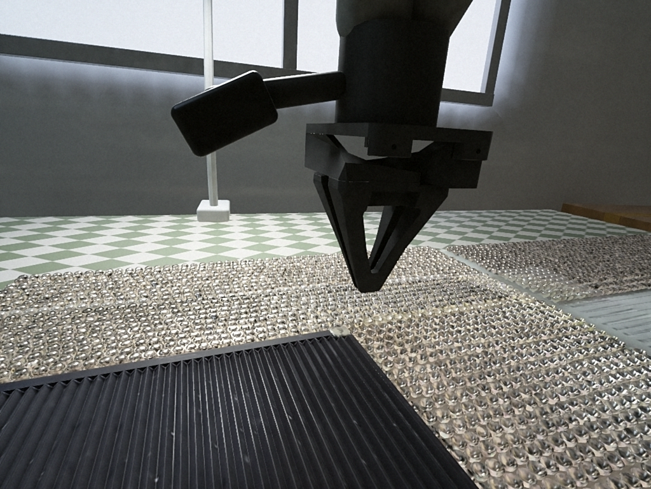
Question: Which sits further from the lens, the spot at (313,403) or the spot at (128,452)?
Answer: spot at (313,403)

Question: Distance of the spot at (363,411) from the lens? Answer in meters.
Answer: 0.145

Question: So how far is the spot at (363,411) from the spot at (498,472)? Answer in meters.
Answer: 0.054

